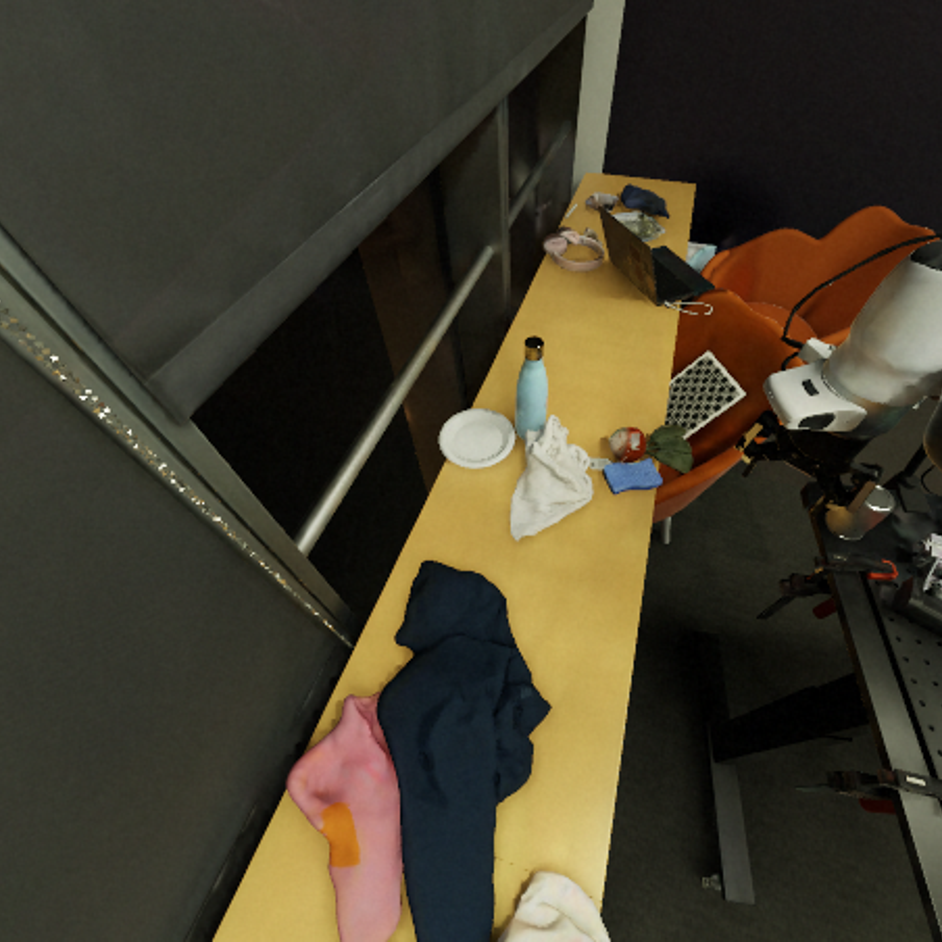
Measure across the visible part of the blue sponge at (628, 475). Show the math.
Real size: about 11.7 cm
Opposite edges: (604, 480), (658, 471)
Apparent size = sqrt((658 - 604)^2 + (480 - 471)^2) = 55 px
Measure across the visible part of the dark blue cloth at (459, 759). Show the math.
Real size: about 21.1 cm
Opposite edges: (385, 740), (528, 778)
Apparent size = sqrt((528 - 385)^2 + (778 - 740)^2) = 148 px
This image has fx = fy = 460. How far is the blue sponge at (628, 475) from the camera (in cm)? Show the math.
Depth = focal length * real size / apparent size = 460 * 11.7 / 55 = 97.9 cm
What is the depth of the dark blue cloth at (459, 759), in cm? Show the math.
Depth = focal length * real size / apparent size = 460 * 21.1 / 148 = 65.6 cm
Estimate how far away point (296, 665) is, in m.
0.719
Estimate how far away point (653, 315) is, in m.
1.347
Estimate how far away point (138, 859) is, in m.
0.497
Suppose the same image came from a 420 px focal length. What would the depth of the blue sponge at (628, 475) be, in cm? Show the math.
Depth = focal length * real size / apparent size = 420 * 11.7 / 55 = 89.3 cm
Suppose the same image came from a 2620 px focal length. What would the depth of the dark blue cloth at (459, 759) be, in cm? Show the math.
Depth = focal length * real size / apparent size = 2620 * 21.1 / 148 = 373.5 cm
